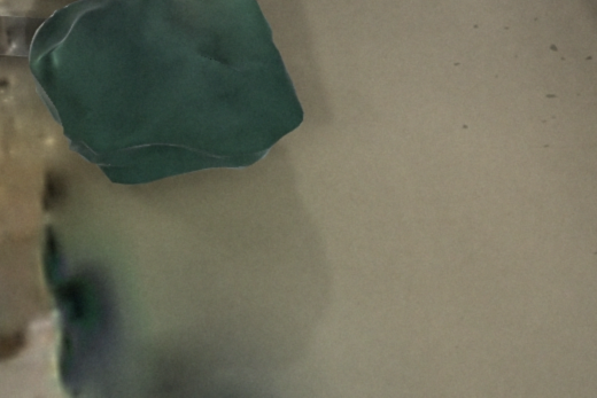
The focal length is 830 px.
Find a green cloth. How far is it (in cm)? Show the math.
Position in the image: (146, 99)
Endpoints: (53, 119), (276, 46)
Apparent span = √((276 − 53)² + (119 − 46)²) = 235 px
Physical span ≈ 13.1 cm
Depth = focal length × physical span ÷ apparent span = 830 × 13.1 ÷ 235 = 46.3 cm
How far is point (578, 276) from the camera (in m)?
0.550
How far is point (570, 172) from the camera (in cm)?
57.8
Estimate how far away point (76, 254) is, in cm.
46.9
